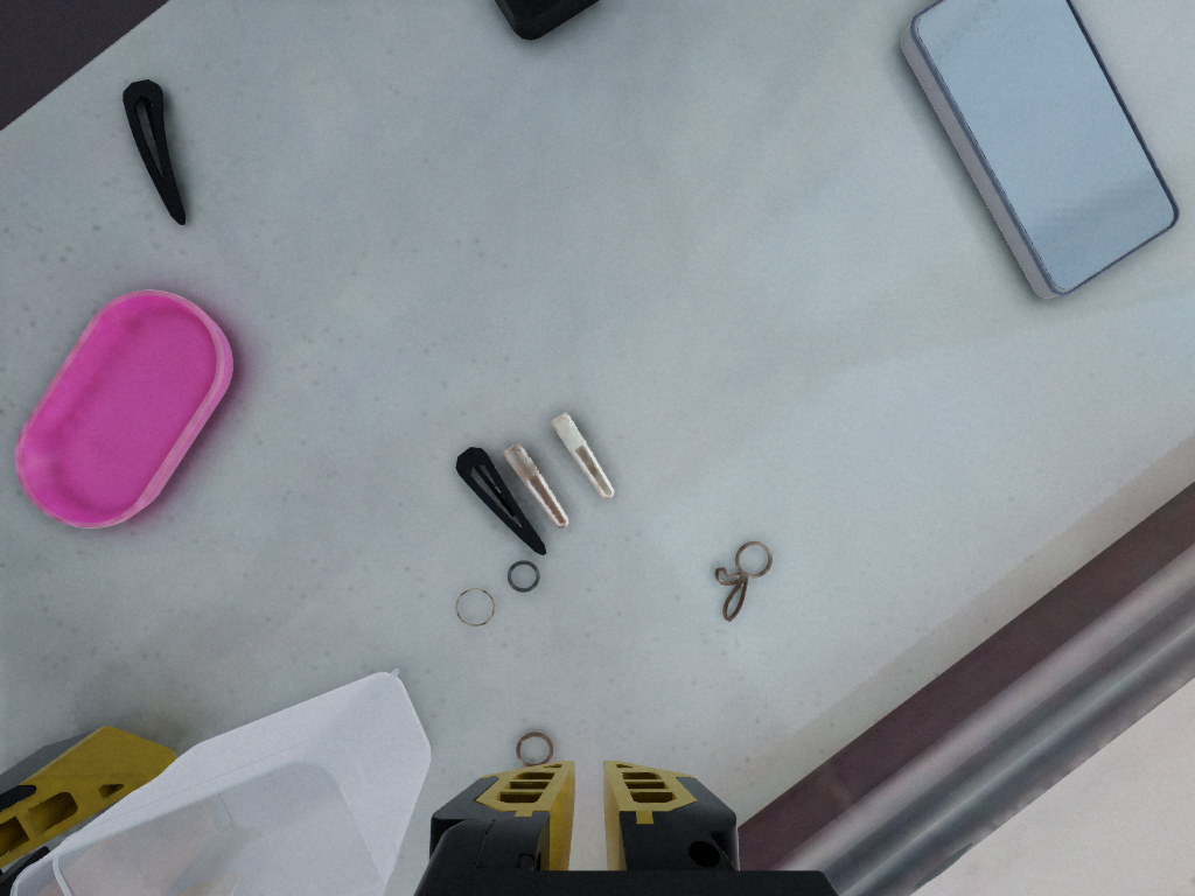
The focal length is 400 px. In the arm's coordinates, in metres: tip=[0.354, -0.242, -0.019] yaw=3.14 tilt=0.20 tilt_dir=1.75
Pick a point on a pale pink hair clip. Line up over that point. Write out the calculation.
Pale pink hair clip: at (559, 518)
Spot straight below the gripper: (587, 658)
Gap right in the image ~ -0.014 m
Gap up in the image ~ 0.077 m
Image right, in the arm's axes = (cos(yaw), sin(yaw)) = (cos(3.14), sin(3.14)) = (-1.000, 0.002)
Image up, in the arm's axes = (-sin(yaw), cos(yaw)) = (-0.002, -1.000)
Move = gap right * image right + gap up * image up = -0.014 * (-1.000, 0.002) + 0.077 * (-0.002, -1.000) = (0.014, -0.077) m
Target = tip + move = (0.354, -0.242) + (0.014, -0.077) = (0.368, -0.319) m
Length of the move = sqrt(0.014**2 + (-0.077)**2) = 0.078 m
Already lined up (within 0.02 m)? 0.078 >= 0.02, so no
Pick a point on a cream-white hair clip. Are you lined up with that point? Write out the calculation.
Cream-white hair clip: at (566, 424)
Spot straight below the gripper: (587, 658)
Gap right in the image ~ -0.010 m
Gap up in the image ~ 0.126 m
Image right, in the arm's axes = (cos(yaw), sin(yaw)) = (cos(3.14), sin(3.14)) = (-1.000, 0.002)
Image up, in the arm's axes = (-sin(yaw), cos(yaw)) = (-0.002, -1.000)
Move = gap right * image right + gap up * image up = -0.010 * (-1.000, 0.002) + 0.126 * (-0.002, -1.000) = (0.010, -0.126) m
Target = tip + move = (0.354, -0.242) + (0.010, -0.126) = (0.364, -0.368) m
Length of the move = sqrt(0.010**2 + (-0.126)**2) = 0.126 m
Lined up (within 0.02 m)? 0.126 >= 0.02, so no
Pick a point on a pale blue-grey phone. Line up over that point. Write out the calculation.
Pale blue-grey phone: at (997, 111)
Spot straight below the gripper: (587, 658)
Gap right in the image ~ 0.205 m
Gap up in the image ~ 0.280 m
Image right, in the arm's axes = (cos(yaw), sin(yaw)) = (cos(3.14), sin(3.14)) = (-1.000, 0.002)
Image up, in the arm's axes = (-sin(yaw), cos(yaw)) = (-0.002, -1.000)
Move = gap right * image right + gap up * image up = 0.205 * (-1.000, 0.002) + 0.280 * (-0.002, -1.000) = (-0.206, -0.280) m
Target = tip + move = (0.354, -0.242) + (-0.206, -0.280) = (0.148, -0.522) m
Length of the move = sqrt((-0.206)**2 + (-0.280)**2) = 0.348 m
Already lined up (within 0.02 m)? 0.348 >= 0.02, so no
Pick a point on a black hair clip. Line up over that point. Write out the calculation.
Black hair clip: at (509, 502)
Spot straight below the gripper: (587, 658)
Gap right in the image ~ -0.039 m
Gap up in the image ~ 0.086 m
Image right, in the arm's axes = (cos(yaw), sin(yaw)) = (cos(3.14), sin(3.14)) = (-1.000, 0.002)
Image up, in the arm's axes = (-sin(yaw), cos(yaw)) = (-0.002, -1.000)
Move = gap right * image right + gap up * image up = -0.039 * (-1.000, 0.002) + 0.086 * (-0.002, -1.000) = (0.039, -0.086) m
Target = tip + move = (0.354, -0.242) + (0.039, -0.086) = (0.393, -0.328) m
Length of the move = sqrt(0.039**2 + (-0.086)**2) = 0.094 m
Already lined up (within 0.02 m)? 0.094 >= 0.02, so no
